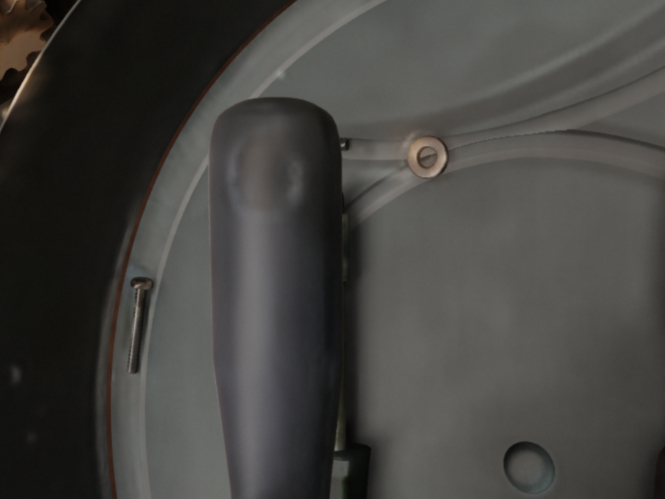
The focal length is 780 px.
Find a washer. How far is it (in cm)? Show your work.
Position in the image: (438, 147)
Opposite edges: (428, 135), (428, 178)
Apparent size = 178 - 135 = 43 px
True size ≈ 1.2 cm
Depth = focal length · true size / apparent size = 780 · 1.2 / 43 = 21.8 cm
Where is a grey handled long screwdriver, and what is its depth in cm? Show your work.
Position in the image: (279, 299)
Opposite edges: (212, 339), (343, 338)
Apparent size = √((343 - 212)² + (339 - 338)²) = 131 px
True size ≈ 2.3 cm
Depth = focal length · true size / apparent size = 780 · 2.3 / 131 = 13.7 cm
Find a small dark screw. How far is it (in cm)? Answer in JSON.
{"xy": [133, 363], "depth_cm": 27.6}
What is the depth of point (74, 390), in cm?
27.1
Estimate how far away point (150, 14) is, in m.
0.216
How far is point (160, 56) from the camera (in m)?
0.235
